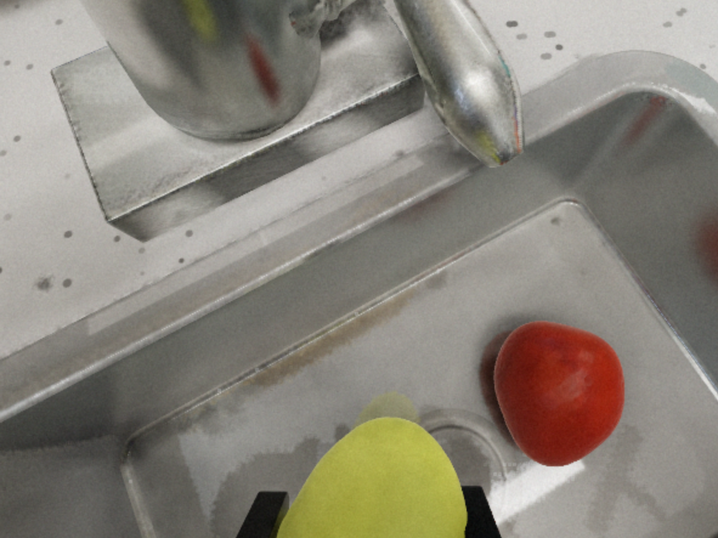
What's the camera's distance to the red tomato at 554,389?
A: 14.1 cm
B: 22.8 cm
A
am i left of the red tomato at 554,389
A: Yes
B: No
A
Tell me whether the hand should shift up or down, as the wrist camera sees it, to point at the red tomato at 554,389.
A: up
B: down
A
